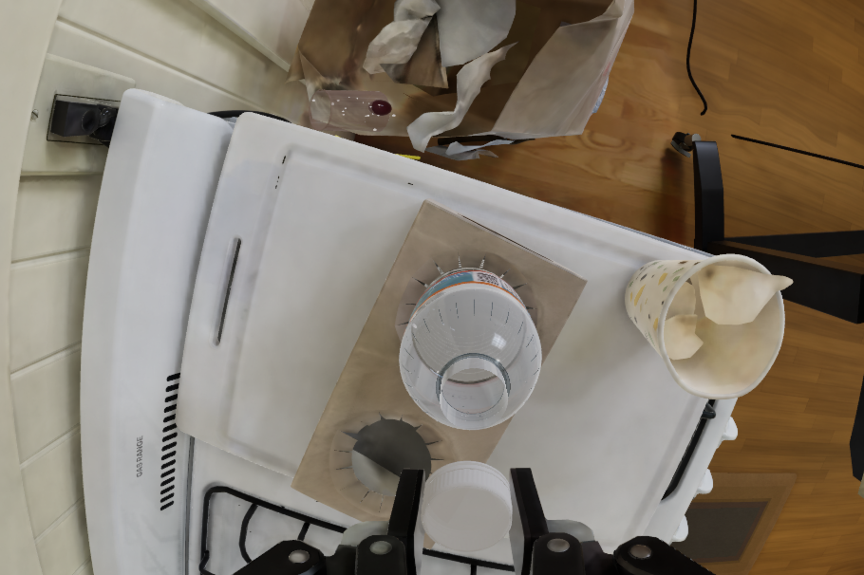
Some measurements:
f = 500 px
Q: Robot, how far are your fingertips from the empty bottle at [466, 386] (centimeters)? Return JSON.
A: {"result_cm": 12.3}
